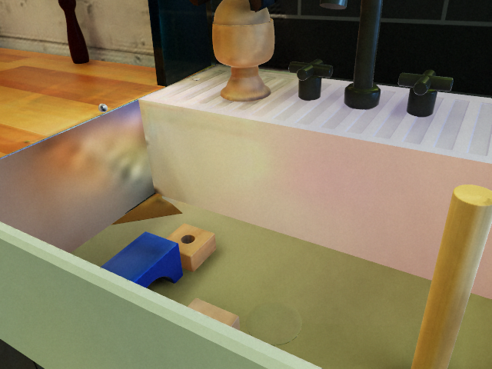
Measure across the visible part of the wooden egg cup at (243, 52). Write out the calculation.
Physical size ≈ 5.7 cm
Endpoints: (242, 25), (247, 101)
Size in the image = √((247 - 242)² + (101 - 25)²) = 76 px
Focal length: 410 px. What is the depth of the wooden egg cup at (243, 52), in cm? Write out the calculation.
Depth = focal length × physical size / size in the image = 410 × 5.7 / 76 = 30.8 cm
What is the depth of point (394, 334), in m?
0.241
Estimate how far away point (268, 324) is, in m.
0.250
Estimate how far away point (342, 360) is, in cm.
22.8
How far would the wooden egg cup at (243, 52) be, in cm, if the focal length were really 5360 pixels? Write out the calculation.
Depth = focal length × physical size / size in the image = 5360 × 5.7 / 76 = 402.0 cm
